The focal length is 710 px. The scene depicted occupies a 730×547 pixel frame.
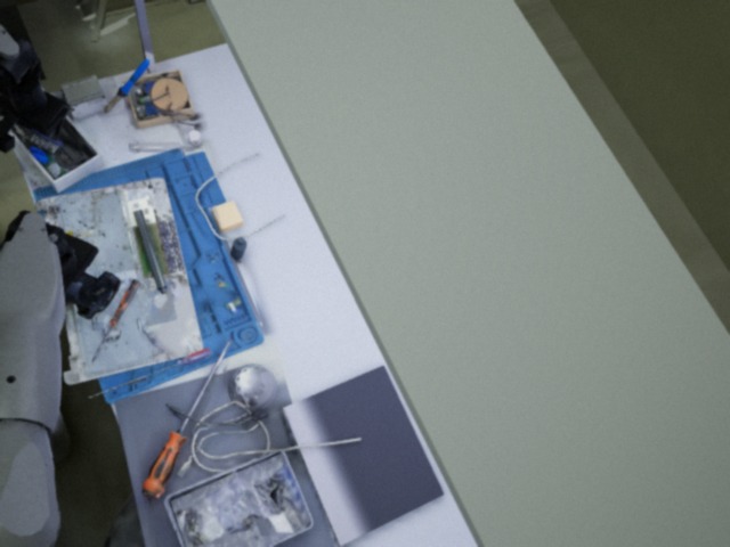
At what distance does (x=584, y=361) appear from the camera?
2.144 ft

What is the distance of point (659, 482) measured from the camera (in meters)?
0.624

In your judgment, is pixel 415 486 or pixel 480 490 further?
pixel 415 486

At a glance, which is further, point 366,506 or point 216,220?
point 216,220

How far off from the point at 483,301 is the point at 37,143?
1.084 m

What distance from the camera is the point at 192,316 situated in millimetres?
1331

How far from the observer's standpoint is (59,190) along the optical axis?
4.514ft

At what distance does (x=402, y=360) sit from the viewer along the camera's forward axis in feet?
2.051

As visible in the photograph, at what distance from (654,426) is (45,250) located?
2.706 feet

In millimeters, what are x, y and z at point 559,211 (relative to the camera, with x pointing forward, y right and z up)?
(708, 194, 62)

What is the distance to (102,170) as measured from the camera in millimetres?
1413

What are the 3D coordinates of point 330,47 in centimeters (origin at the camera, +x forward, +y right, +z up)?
(73.4, -3.6, 23.4)

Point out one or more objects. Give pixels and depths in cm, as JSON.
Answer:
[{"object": "orange large screwdriver", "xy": [163, 470], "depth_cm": 119.7}, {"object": "dark grey rectangular slab", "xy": [373, 463], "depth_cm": 128.1}, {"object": "small wooden box", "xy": [149, 99], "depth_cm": 147.2}, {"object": "blue silicone mat", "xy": [170, 166], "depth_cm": 144.3}, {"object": "white tool box", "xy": [89, 163], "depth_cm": 137.5}]

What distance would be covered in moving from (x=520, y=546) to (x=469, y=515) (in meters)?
0.049

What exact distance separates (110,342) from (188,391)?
16.9cm

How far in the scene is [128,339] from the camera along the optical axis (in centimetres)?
129.7

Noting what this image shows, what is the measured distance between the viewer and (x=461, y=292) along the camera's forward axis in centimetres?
65.9

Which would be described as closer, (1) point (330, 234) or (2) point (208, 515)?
(1) point (330, 234)
